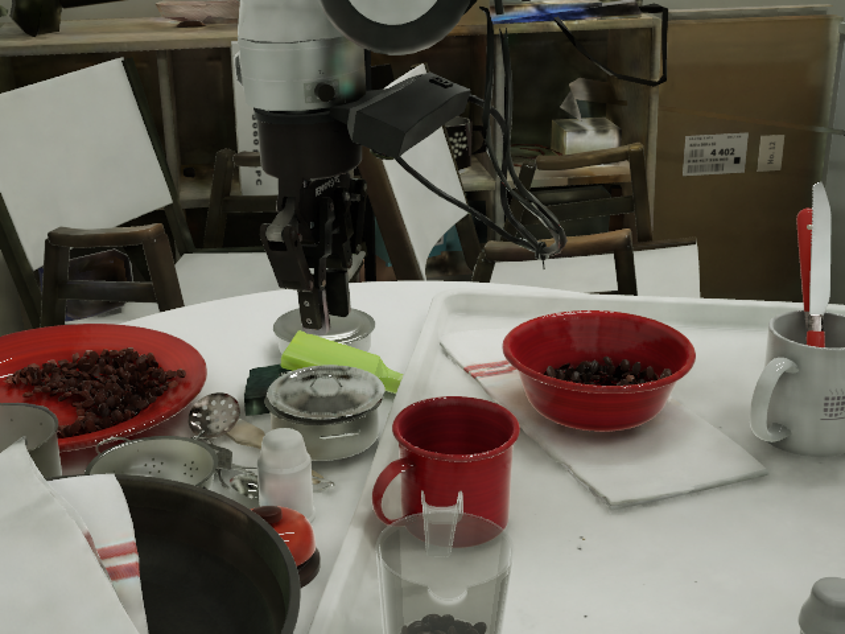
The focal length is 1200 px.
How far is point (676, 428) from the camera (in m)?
1.01
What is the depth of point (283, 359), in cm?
109.8
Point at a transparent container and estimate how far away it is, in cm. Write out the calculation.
Pixel: (415, 554)
Edge pixels: (377, 562), (513, 562)
Size in pixels = 513 - 377 = 136 px
Real size ≈ 7.9 cm
Depth = focal length * real size / size in pixels = 1200 * 7.9 / 136 = 69.7 cm
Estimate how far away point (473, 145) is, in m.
2.82
